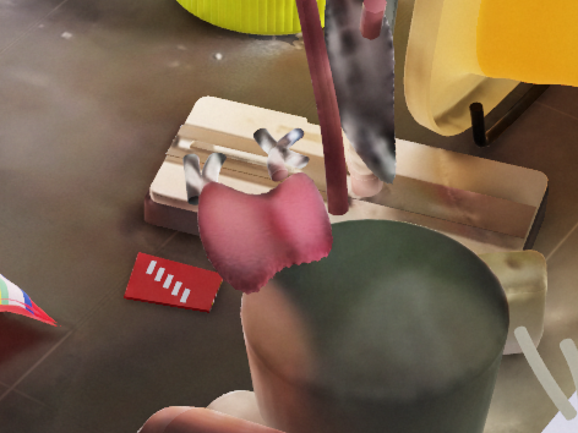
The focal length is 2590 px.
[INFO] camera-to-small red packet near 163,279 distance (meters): 2.40
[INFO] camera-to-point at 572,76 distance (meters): 2.39
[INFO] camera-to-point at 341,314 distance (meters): 2.12
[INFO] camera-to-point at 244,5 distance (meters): 2.65
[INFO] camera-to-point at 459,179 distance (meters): 2.45
